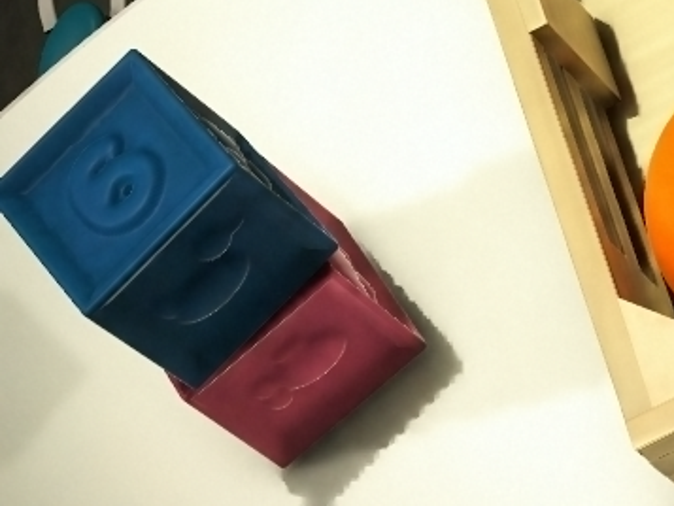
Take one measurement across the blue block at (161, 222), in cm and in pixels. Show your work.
Physical size ≈ 7.5 cm
Edges: (58, 120), (263, 324)
Size in the image = √((263 - 58)² + (324 - 120)²) = 289 px
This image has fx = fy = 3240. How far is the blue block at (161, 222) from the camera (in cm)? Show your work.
Distance from the camera = focal length × physical size / size in the image = 3240 × 7.5 / 289 = 84.1 cm
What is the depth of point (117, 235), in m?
0.82
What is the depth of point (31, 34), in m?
2.01
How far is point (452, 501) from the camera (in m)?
0.87
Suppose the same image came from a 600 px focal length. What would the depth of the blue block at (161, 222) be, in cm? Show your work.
Distance from the camera = focal length × physical size / size in the image = 600 × 7.5 / 289 = 15.6 cm
